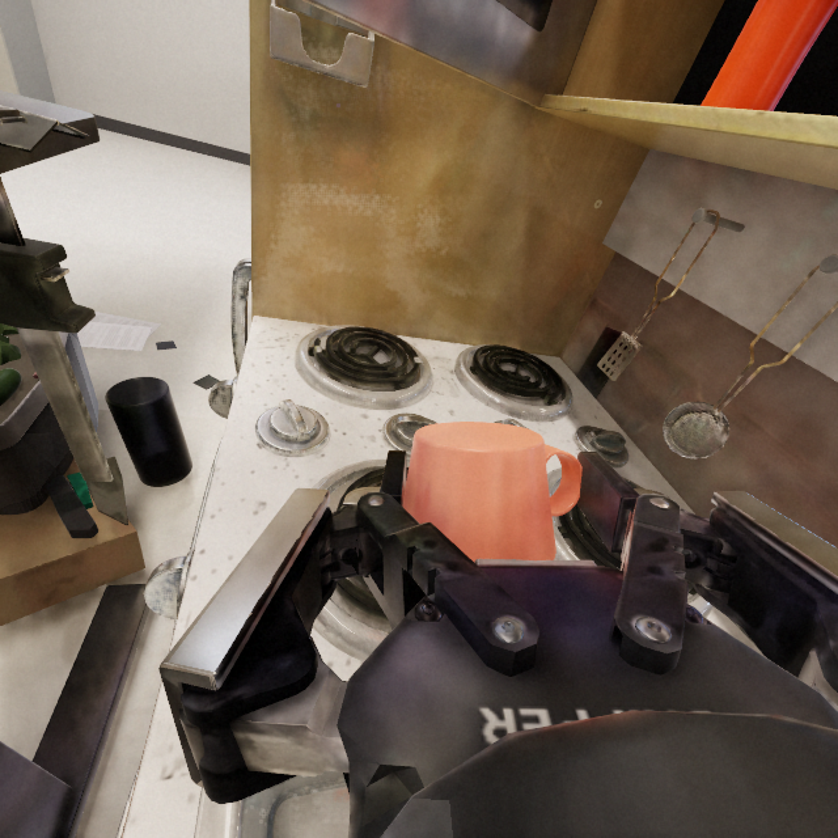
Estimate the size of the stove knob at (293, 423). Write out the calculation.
Actual size: about 3.5 cm
Edges: (272, 411), (312, 434)
Size in pixels = sqrt((312 - 272)^2 + (434 - 411)^2) = 46 px
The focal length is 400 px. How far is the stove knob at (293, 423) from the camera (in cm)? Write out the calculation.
Depth = focal length * actual size / size in pixels = 400 * 3.5 / 46 = 30.4 cm
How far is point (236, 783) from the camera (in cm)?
6.8
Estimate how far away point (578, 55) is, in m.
0.329
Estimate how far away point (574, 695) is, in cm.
6.4
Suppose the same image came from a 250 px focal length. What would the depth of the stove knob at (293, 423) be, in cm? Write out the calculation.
Depth = focal length * actual size / size in pixels = 250 * 3.5 / 46 = 19.0 cm
